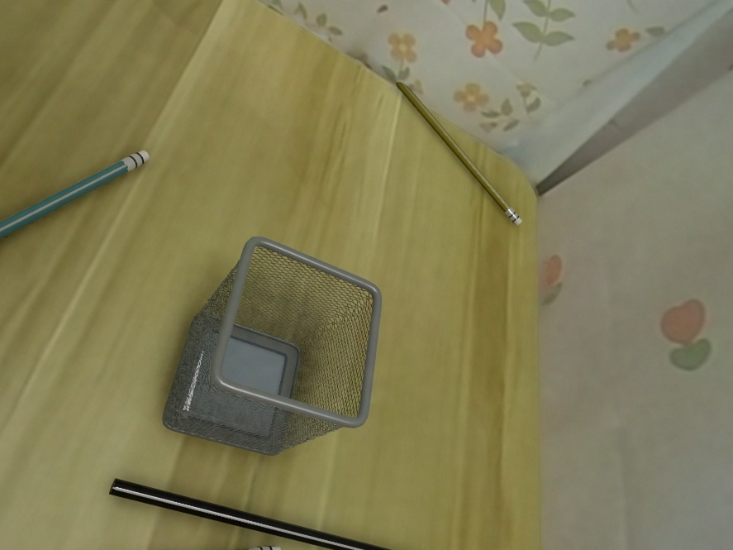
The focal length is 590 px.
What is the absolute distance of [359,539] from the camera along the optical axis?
345 mm

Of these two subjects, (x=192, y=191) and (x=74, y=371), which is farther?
(x=192, y=191)

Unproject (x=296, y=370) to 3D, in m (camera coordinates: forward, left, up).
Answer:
(0.365, 0.043, -0.058)

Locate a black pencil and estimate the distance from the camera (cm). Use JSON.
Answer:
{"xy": [293, 533], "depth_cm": 32.0}

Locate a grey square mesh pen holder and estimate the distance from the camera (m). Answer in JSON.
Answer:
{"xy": [231, 360], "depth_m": 0.346}

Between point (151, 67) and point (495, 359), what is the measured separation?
327 millimetres

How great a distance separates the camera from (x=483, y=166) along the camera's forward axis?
560 millimetres

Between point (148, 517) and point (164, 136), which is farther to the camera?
point (164, 136)

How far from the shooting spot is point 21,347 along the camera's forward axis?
29.6 cm

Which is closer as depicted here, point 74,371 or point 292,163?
point 74,371

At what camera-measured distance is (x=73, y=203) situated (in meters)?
0.339

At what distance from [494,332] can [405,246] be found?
10.2cm

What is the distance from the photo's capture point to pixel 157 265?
1.148ft

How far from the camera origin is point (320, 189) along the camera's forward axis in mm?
440

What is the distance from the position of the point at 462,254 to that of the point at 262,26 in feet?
0.807

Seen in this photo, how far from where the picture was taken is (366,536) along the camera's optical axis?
348 mm

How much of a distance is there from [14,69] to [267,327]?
0.693 ft

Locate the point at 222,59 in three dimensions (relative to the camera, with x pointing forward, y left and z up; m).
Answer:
(0.442, 0.106, 0.160)

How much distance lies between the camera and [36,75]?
36.0 cm

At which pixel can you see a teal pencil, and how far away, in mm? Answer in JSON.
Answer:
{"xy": [40, 208], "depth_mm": 321}
